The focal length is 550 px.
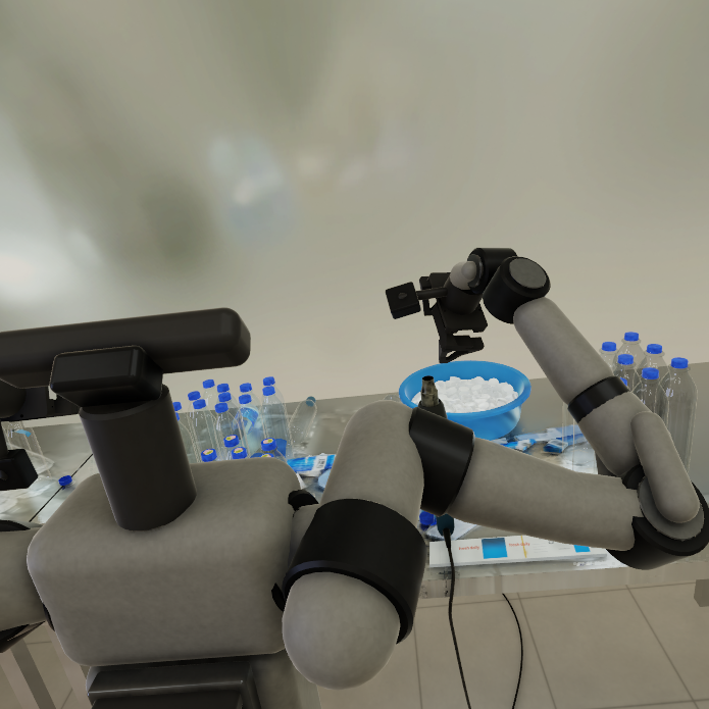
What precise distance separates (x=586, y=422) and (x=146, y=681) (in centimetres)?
45.9

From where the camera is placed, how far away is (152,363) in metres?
0.371

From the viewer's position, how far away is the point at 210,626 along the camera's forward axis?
408mm

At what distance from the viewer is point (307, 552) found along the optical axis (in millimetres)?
376

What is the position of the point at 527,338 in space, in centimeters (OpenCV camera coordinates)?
(19.8, -1.8, 61.7)

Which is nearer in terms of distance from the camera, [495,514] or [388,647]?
[388,647]

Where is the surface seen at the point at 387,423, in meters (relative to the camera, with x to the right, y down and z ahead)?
(0.029, 0.061, 0.482)

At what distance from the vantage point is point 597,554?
3.027ft

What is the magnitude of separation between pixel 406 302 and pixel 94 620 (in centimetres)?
51.4

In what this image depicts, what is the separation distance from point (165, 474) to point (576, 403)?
412 millimetres

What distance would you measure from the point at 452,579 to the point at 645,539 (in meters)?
0.495

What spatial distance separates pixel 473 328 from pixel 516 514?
35.0 centimetres

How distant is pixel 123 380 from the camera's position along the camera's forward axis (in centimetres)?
34.8

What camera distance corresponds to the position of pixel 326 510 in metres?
0.406

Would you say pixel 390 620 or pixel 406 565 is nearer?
pixel 390 620

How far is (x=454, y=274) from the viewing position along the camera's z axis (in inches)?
28.68

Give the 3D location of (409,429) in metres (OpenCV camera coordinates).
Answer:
(0.049, 0.067, 0.483)

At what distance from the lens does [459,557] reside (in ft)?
3.144

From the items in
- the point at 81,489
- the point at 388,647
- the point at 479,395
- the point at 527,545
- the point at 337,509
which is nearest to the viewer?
the point at 388,647

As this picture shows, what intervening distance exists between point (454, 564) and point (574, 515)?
523 mm

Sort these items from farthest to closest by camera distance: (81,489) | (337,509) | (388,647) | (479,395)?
(479,395) → (81,489) → (337,509) → (388,647)

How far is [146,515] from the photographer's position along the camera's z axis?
389 millimetres

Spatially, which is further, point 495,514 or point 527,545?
point 527,545
